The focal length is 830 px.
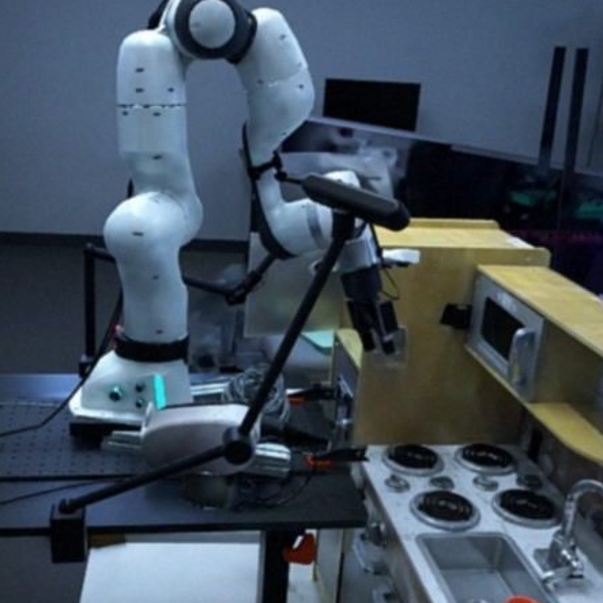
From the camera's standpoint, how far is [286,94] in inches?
52.79

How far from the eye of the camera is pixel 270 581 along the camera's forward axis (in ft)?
5.236

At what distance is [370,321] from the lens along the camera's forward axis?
1.545m

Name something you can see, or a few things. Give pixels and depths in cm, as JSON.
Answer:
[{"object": "metallic cylinder", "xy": [202, 497], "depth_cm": 128.3}, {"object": "microwave door", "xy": [502, 336], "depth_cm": 165.4}]

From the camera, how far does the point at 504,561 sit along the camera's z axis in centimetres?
152.0

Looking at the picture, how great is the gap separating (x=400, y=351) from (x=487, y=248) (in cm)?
28.0

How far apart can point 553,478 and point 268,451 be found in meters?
0.700

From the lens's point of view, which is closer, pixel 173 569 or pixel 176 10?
pixel 176 10

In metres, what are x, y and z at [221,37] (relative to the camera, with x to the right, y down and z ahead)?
(-0.119, -0.389, 1.238)

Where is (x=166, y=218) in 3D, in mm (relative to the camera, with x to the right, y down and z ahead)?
(-214, -132, 1310)

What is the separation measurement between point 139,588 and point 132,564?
113 mm

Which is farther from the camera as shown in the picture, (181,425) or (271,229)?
(271,229)

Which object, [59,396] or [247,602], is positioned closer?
[59,396]

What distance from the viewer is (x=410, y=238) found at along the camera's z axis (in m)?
1.877

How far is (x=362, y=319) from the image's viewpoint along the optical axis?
160.7 cm

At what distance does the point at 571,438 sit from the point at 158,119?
847mm

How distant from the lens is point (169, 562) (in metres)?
2.284

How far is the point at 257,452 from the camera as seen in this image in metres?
1.370
